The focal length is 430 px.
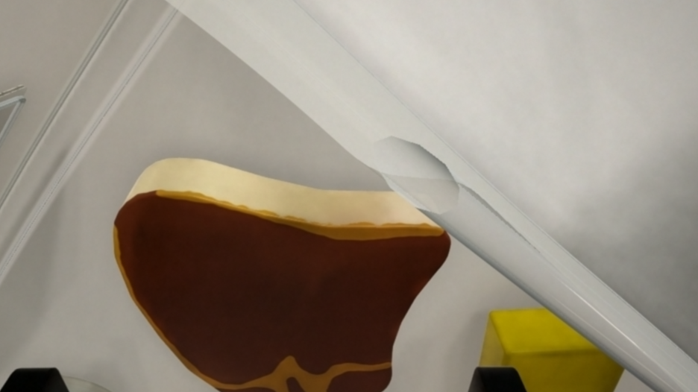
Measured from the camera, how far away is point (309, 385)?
109 millimetres

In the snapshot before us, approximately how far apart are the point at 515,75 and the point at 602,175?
0.033 m

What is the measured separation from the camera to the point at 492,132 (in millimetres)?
92

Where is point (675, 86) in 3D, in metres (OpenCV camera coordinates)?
(0.063, -0.022, 0.089)

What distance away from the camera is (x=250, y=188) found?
81 millimetres

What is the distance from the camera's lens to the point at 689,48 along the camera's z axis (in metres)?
0.085

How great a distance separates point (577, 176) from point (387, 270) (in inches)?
1.90

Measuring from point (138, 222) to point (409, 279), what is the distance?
2.12 inches

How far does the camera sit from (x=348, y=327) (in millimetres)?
97

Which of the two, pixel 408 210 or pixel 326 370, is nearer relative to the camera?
pixel 408 210

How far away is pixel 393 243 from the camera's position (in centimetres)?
8.3

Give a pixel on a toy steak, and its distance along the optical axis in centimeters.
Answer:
(328,276), 8.7 centimeters

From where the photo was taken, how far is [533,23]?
0.262 ft

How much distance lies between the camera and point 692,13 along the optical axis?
81 mm

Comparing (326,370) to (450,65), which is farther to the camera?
(326,370)

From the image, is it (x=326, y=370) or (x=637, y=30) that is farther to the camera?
(x=326, y=370)

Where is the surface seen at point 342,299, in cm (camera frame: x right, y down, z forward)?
(-0.2, 2.2, 9.1)

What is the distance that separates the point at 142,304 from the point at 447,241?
64 millimetres
